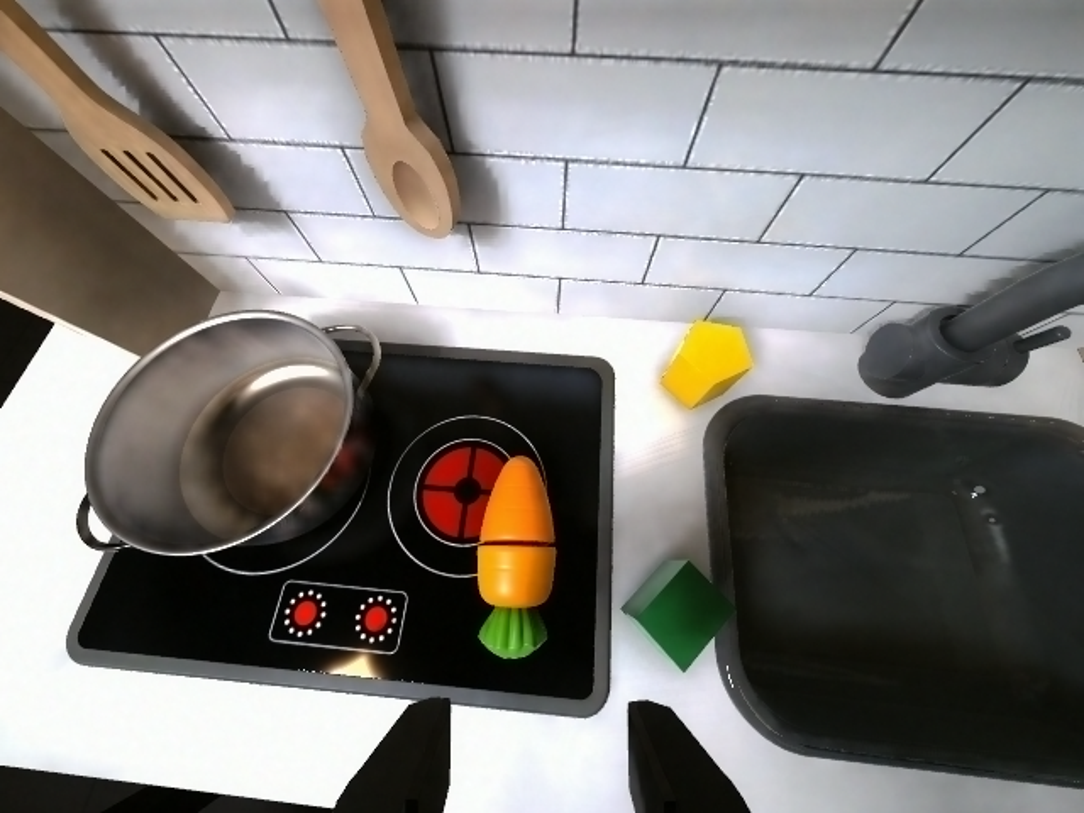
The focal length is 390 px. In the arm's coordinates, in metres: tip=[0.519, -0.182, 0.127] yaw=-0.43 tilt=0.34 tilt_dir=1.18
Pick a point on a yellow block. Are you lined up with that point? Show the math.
Yellow block: at (691, 365)
Spot straight below the gripper: (542, 662)
Error right in the picture ≈ 0.081 m
Error up in the picture ≈ 0.145 m
Picture right, in the arm's axes = (cos(yaw), sin(yaw)) = (cos(-0.43), sin(-0.43)) = (0.909, -0.417)
Picture up, in the arm's axes = (-sin(yaw), cos(yaw)) = (0.417, 0.909)
Move = error right × picture right + error up × picture up = 0.081 × (0.909, -0.417) + 0.145 × (0.417, 0.909) = (0.134, 0.098) m
Goal = tip + move = (0.519, -0.182) + (0.134, 0.098) = (0.653, -0.084) m
Distance to move = √(0.134² + 0.098²) = 0.166 m
Lined up (within 0.02 m)? 0.166 ≥ 0.02, so no
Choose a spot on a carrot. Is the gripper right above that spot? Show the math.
Carrot: at (517, 481)
Spot straight below the gripper: (542, 662)
Error right in the picture ≈ -0.012 m
Error up in the picture ≈ 0.082 m
Picture right, in the arm's axes = (cos(yaw), sin(yaw)) = (cos(-0.43), sin(-0.43)) = (0.909, -0.417)
Picture up, in the arm's axes = (-sin(yaw), cos(yaw)) = (0.417, 0.909)
Move = error right × picture right + error up × picture up = -0.012 × (0.909, -0.417) + 0.082 × (0.417, 0.909) = (0.023, 0.080) m
Goal = tip + move = (0.519, -0.182) + (0.023, 0.080) = (0.542, -0.102) m
Distance to move = √(0.023² + 0.080²) = 0.083 m
Lined up (within 0.02 m)? 0.083 ≥ 0.02, so no
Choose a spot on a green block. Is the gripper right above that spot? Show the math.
Green block: at (674, 617)
Spot straight below the gripper: (542, 662)
Error right in the picture ≈ 0.057 m
Error up in the picture ≈ 0.024 m
Picture right, in the arm's axes = (cos(yaw), sin(yaw)) = (cos(-0.43), sin(-0.43)) = (0.909, -0.417)
Picture up, in the arm's axes = (-sin(yaw), cos(yaw)) = (0.417, 0.909)
Move = error right × picture right + error up × picture up = 0.057 × (0.909, -0.417) + 0.024 × (0.417, 0.909) = (0.062, -0.002) m
Goal = tip + move = (0.519, -0.182) + (0.062, -0.002) = (0.581, -0.184) m
Distance to move = √(0.062² + (-0.002)²) = 0.062 m
Lined up (within 0.02 m)? 0.062 ≥ 0.02, so no
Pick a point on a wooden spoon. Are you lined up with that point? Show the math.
Wooden spoon: at (409, 156)
Spot straight below the gripper: (542, 662)
Error right in the picture ≈ -0.048 m
Error up in the picture ≈ 0.187 m
Picture right, in the arm's axes = (cos(yaw), sin(yaw)) = (cos(-0.43), sin(-0.43)) = (0.909, -0.417)
Picture up, in the arm's axes = (-sin(yaw), cos(yaw)) = (0.417, 0.909)
Move = error right × picture right + error up × picture up = -0.048 × (0.909, -0.417) + 0.187 × (0.417, 0.909) = (0.034, 0.190) m
Goal = tip + move = (0.519, -0.182) + (0.034, 0.190) = (0.553, 0.008) m
Distance to move = √(0.034² + 0.190²) = 0.193 m
Lined up (within 0.02 m)? 0.193 ≥ 0.02, so no
